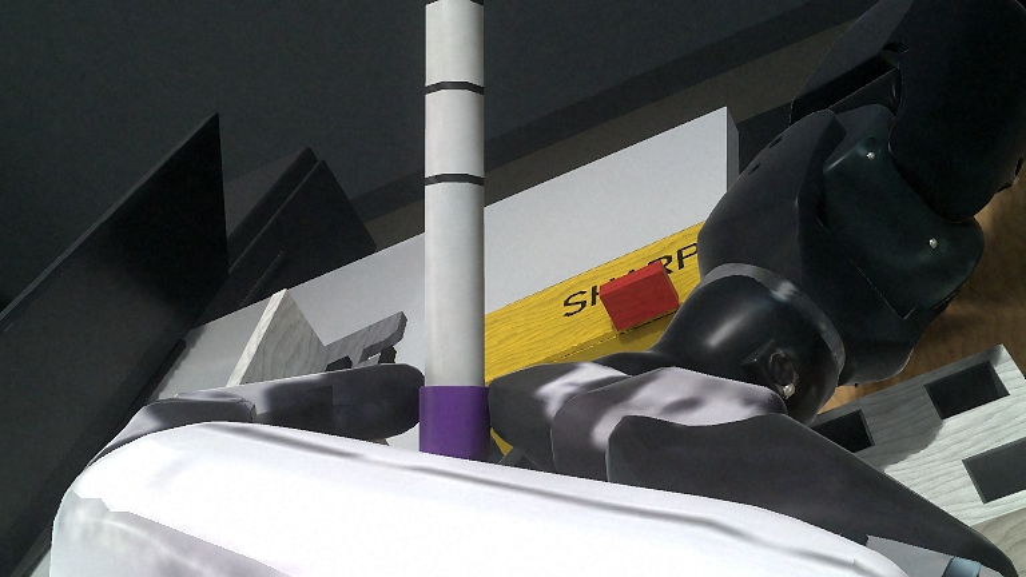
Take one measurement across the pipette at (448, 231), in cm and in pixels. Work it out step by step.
Actual span ~ 1.0 cm
Edges: (425, 231), (484, 231)
Apparent span = 484 - 425 = 59 px
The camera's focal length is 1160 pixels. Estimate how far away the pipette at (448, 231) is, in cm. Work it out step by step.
Distance = focal length * actual span / apparent span = 1160 * 1.0 / 59 = 19.7 cm
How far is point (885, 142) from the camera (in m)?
0.386
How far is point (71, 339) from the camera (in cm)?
94.7
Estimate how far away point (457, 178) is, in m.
0.195
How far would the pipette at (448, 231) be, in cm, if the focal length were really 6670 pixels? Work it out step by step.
Distance = focal length * actual span / apparent span = 6670 * 1.0 / 59 = 113.1 cm
